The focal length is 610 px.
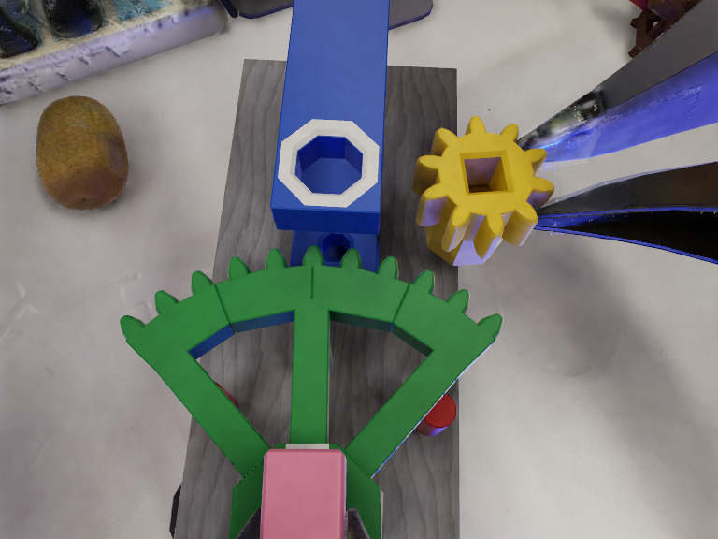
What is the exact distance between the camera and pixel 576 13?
18.39 inches

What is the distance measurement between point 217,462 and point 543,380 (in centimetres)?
25.1

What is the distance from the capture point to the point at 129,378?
0.366 meters

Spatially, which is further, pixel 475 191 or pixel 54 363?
pixel 54 363

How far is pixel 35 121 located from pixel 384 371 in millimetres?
372

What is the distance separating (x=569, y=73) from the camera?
1.467ft

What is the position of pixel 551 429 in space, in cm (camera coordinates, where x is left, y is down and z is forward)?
(-11.3, 9.4, 35.6)

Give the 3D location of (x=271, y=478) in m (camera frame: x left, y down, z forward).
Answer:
(0.014, 0.033, 0.095)

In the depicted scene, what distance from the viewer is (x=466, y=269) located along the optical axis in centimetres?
39.2

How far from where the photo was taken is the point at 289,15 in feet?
1.526

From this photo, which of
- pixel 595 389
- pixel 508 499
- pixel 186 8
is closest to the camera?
pixel 508 499

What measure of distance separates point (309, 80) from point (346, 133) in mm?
17

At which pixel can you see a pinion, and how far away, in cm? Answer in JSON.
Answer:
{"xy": [481, 170], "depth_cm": 15.7}

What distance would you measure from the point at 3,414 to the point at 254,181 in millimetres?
264

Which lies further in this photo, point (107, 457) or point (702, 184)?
point (107, 457)

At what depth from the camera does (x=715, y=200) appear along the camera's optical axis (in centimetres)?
13.2

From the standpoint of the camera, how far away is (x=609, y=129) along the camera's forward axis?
154 millimetres

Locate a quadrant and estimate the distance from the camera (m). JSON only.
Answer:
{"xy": [284, 301], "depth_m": 0.141}

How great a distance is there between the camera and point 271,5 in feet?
1.510

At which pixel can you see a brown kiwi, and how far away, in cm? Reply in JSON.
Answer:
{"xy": [64, 145], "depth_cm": 35.9}
